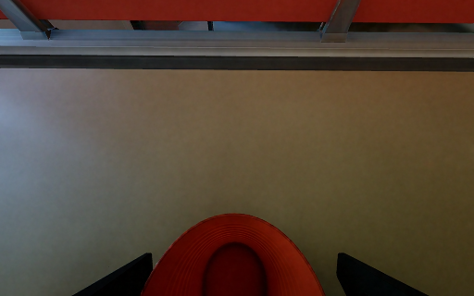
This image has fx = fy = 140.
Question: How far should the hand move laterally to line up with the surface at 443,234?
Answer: right: 206 millimeters

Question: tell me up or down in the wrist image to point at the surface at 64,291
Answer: down

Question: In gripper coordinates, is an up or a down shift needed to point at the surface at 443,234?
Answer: down

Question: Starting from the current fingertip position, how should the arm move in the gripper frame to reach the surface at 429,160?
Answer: right: 261 millimeters, then up: 34 millimeters, then forward: 120 millimeters

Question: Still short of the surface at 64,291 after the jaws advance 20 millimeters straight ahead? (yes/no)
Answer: yes

